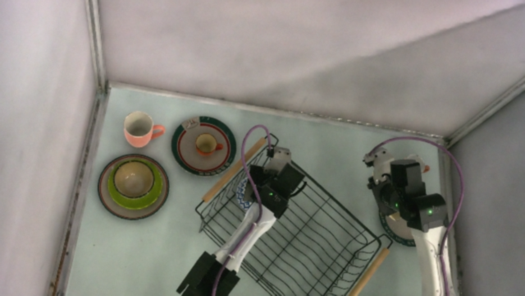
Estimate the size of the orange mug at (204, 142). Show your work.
True span ≈ 7.1 cm
Edges: (198, 136), (214, 152)
Span in pixels = √((214 - 198)² + (152 - 136)²) = 23 px
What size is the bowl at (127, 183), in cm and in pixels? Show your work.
True span ≈ 11.3 cm
Edges: (119, 193), (148, 165)
Span in pixels = √((148 - 119)² + (193 - 165)²) = 40 px
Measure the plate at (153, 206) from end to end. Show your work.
True span ≈ 20.0 cm
Edges: (97, 187), (169, 187)
Span in pixels = 169 - 97 = 72 px
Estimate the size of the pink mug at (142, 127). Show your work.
True span ≈ 9.3 cm
Edges: (132, 112), (150, 140)
Span in pixels = √((150 - 132)² + (140 - 112)²) = 33 px
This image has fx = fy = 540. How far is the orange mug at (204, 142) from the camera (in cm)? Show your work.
Distance = focal length × true span / span in pixels = 540 × 7.1 / 23 = 166.7 cm
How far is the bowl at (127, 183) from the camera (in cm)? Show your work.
Distance = focal length × true span / span in pixels = 540 × 11.3 / 40 = 152.6 cm
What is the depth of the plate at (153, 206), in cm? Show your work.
Distance = focal length × true span / span in pixels = 540 × 20.0 / 72 = 150.0 cm
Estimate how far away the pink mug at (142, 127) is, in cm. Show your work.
Distance = focal length × true span / span in pixels = 540 × 9.3 / 33 = 152.2 cm
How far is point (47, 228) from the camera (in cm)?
131.5
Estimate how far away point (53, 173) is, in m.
1.286
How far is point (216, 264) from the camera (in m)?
1.088
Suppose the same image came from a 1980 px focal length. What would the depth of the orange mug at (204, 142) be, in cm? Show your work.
Distance = focal length × true span / span in pixels = 1980 × 7.1 / 23 = 611.2 cm
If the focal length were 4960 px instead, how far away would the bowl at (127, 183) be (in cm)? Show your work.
Distance = focal length × true span / span in pixels = 4960 × 11.3 / 40 = 1401.2 cm
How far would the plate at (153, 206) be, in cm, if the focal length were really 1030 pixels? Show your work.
Distance = focal length × true span / span in pixels = 1030 × 20.0 / 72 = 286.1 cm
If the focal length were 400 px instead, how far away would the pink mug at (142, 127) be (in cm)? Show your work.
Distance = focal length × true span / span in pixels = 400 × 9.3 / 33 = 112.7 cm
